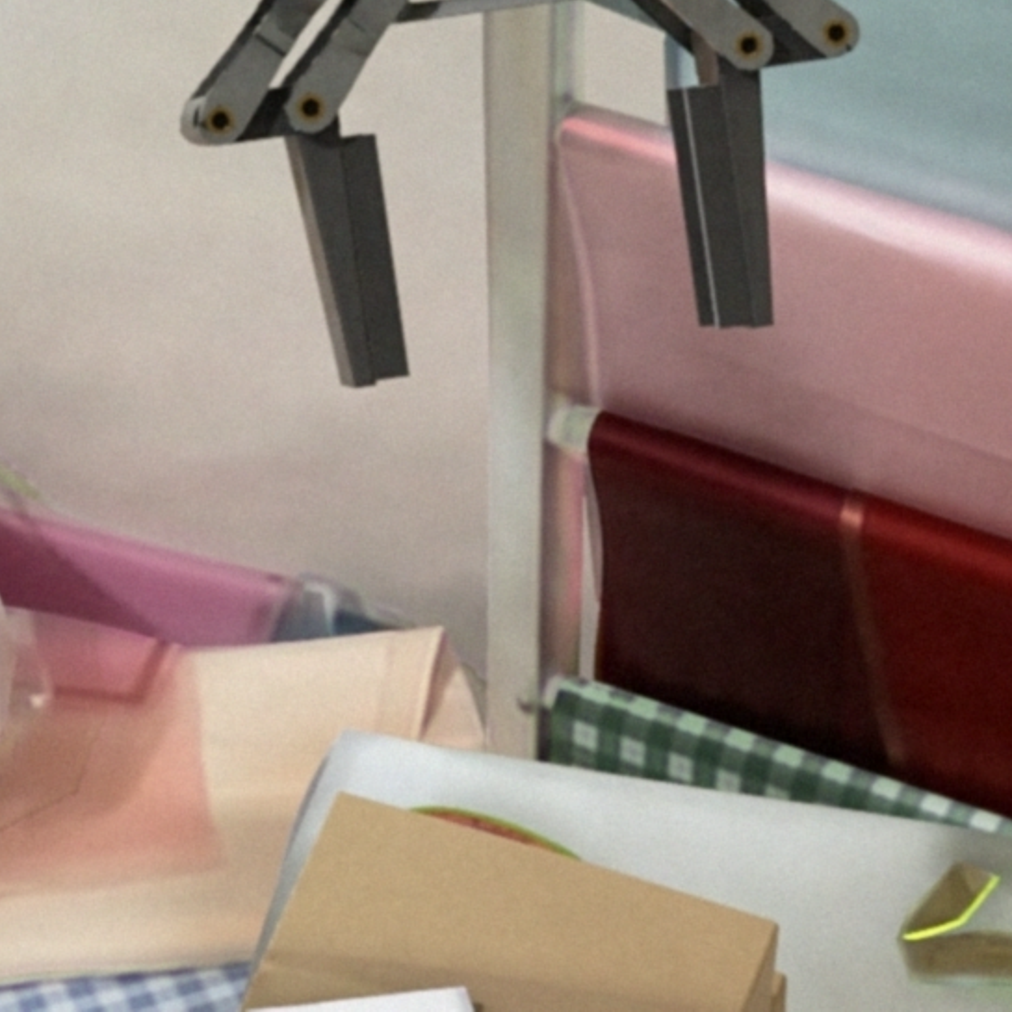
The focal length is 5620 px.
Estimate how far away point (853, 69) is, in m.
1.816
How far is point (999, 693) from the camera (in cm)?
198.1
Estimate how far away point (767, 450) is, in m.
1.959
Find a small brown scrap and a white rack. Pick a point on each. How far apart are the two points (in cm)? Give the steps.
Small brown scrap: pixel (973, 953), depth ≈ 140.6 cm
White rack: pixel (517, 225), depth ≈ 191.5 cm
Gap in the image plane ≈ 22.1 cm
Depth gap = 191.5 − 140.6 = 50.9 cm
Total distance = √(gap in the image plane² + depth gap²) = √(22.1² + 50.9²) = 55.5 cm
